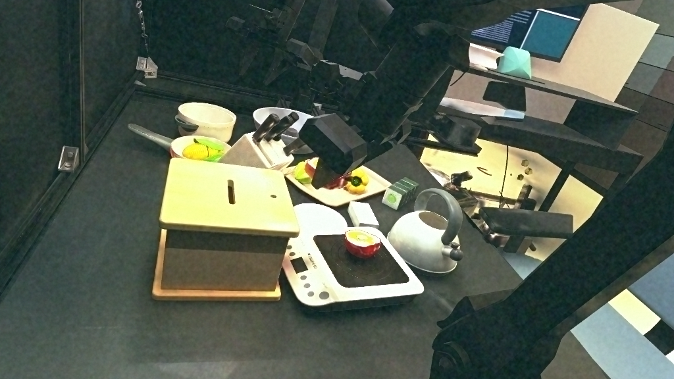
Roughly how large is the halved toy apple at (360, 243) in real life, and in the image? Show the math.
True size ~ 5.0 cm
Endpoints: (344, 237), (377, 250)
Size in pixels = sqrt((377 - 344)**2 + (250 - 237)**2) = 35 px
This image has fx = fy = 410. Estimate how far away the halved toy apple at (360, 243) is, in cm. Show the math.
Distance = focal length * true size / size in pixels = 410 * 5.0 / 35 = 58.6 cm
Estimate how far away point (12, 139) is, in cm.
44.3
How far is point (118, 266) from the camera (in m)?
0.494
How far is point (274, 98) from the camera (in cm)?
124.8
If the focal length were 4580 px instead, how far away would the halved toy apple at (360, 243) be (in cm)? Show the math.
Distance = focal length * true size / size in pixels = 4580 * 5.0 / 35 = 654.3 cm
